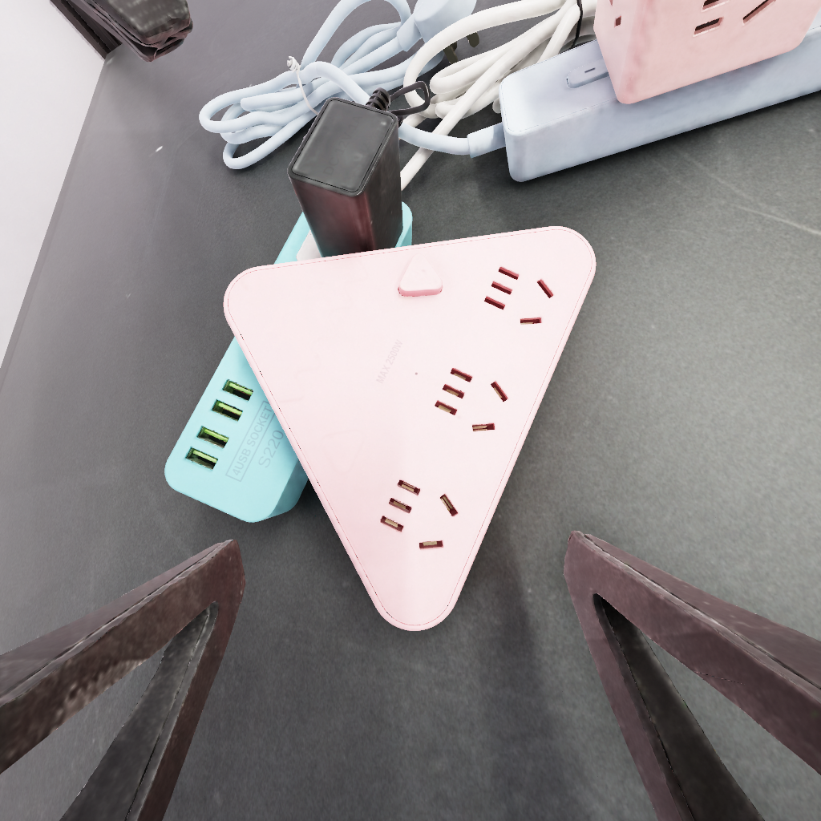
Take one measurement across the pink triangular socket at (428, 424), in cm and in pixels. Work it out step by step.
True size ~ 12.3 cm
Opposite edges: (404, 246), (453, 606)
Apparent size = sqrt((453 - 404)**2 + (606 - 246)**2) = 363 px
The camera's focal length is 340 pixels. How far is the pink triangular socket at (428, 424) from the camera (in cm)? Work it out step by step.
Distance from the camera = focal length * true size / apparent size = 340 * 12.3 / 363 = 11.5 cm
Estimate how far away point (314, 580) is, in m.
0.15
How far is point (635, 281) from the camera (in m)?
0.15
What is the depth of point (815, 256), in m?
0.13
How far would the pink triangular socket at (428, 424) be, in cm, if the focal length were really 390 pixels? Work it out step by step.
Distance from the camera = focal length * true size / apparent size = 390 * 12.3 / 363 = 13.2 cm
